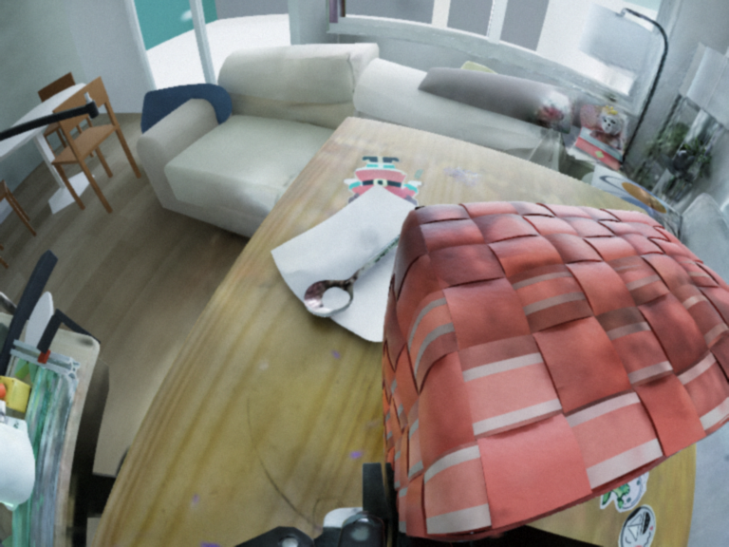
Please report the distance between the lens and the arc lamp at <603, 23>. Measure in centimetres. Round it. Use a full sentence.
Answer:
Seen from the camera, the arc lamp at <603, 23> lies at a depth of 75 cm.
i need the depth for pixel <497, 226>
Measure in centimetres. Round it. Use a full sentence.
Answer:
Relative to the camera, pixel <497, 226> sits at a depth of 8 cm.
Tell me the distance from the viewpoint to the metal spoon at <316, 292>. Measure in centimetres. Round it. Use a full sentence.
Answer:
The metal spoon at <316, 292> is at a depth of 26 cm.
the depth at the red woven basket at <576, 382> (centimetres)? Round it. Use a full sentence.
Answer:
The red woven basket at <576, 382> lies at roughly 5 cm from the camera.
Quick one: depth of pixel <686, 160> (centimetres)? Round it. Use a full sentence.
Answer:
From the lens, pixel <686, 160> is about 99 cm away.
